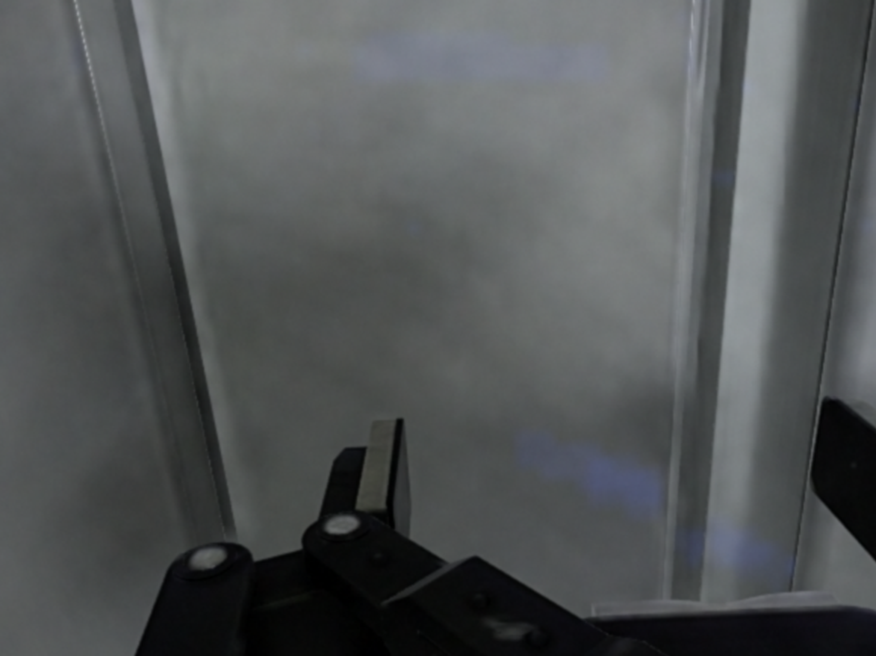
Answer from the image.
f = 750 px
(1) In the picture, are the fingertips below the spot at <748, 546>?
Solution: No.
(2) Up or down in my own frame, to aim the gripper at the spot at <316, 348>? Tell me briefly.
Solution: It's down.
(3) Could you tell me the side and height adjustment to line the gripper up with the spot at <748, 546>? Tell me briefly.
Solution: Roughly 0.056 metres to the right and 0.057 metres down.
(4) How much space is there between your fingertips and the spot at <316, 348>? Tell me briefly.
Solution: Close to 0.119 metres.
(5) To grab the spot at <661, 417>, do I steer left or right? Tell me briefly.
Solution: From what I can see, right.
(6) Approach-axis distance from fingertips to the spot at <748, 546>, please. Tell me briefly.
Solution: 0.037 metres or so.
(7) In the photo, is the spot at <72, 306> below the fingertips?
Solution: No.
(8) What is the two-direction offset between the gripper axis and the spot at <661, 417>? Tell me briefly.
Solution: Shift 0.025 metres to the right and 0.014 metres down.
